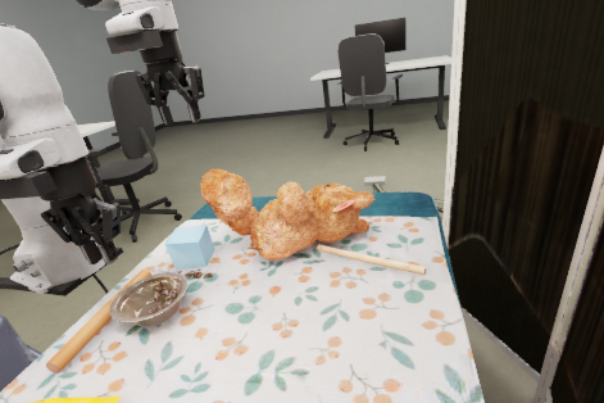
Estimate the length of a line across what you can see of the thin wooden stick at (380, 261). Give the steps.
True size ~ 23.4 cm
Endpoints: (316, 247), (425, 271)
Size in pixels = sqrt((425 - 316)**2 + (271 - 247)**2) = 112 px
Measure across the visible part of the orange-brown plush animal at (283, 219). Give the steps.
True size ~ 34.0 cm
Endpoints: (214, 211), (366, 229)
Size in pixels = sqrt((366 - 214)**2 + (229 - 211)**2) = 153 px
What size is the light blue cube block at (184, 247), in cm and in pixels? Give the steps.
True size ~ 9.9 cm
Endpoints: (166, 249), (212, 244)
Size in pixels = sqrt((212 - 166)**2 + (249 - 244)**2) = 46 px
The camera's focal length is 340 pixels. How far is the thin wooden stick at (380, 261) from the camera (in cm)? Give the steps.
Distance from the camera = focal length * true size / size in pixels = 340 * 23.4 / 112 = 71.0 cm
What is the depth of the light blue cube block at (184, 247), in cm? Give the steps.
Distance from the camera = focal length * true size / size in pixels = 340 * 9.9 / 46 = 73.2 cm
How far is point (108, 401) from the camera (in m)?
0.466
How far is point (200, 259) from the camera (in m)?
0.760
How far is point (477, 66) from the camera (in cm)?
101.5
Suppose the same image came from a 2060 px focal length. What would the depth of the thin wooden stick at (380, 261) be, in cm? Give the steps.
Distance from the camera = focal length * true size / size in pixels = 2060 * 23.4 / 112 = 430.4 cm
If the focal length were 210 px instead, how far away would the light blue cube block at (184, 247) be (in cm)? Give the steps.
Distance from the camera = focal length * true size / size in pixels = 210 * 9.9 / 46 = 45.2 cm
